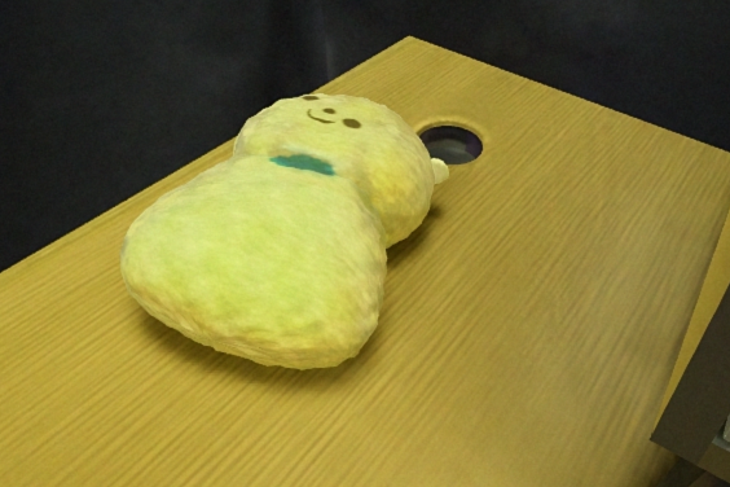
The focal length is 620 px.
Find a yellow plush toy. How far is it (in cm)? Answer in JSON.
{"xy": [316, 266], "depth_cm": 31.4}
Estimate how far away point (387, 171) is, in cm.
38.0
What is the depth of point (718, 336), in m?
0.175
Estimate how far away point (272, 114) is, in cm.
38.7
